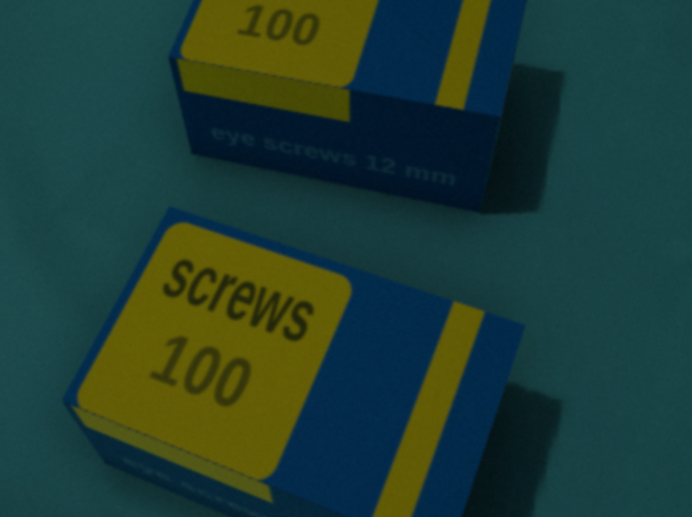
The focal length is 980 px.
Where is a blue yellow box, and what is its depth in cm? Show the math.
Pixel: (312, 75)
Endpoints: (182, 24), (507, 90)
Apparent size = sqrt((507 - 182)^2 + (90 - 24)^2) = 332 px
Physical size ≈ 5.9 cm
Distance = focal length * physical size / apparent size = 980 * 5.9 / 332 = 17.4 cm
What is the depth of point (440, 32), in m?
0.174
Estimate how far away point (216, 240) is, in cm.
15.6
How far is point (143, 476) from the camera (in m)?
0.165
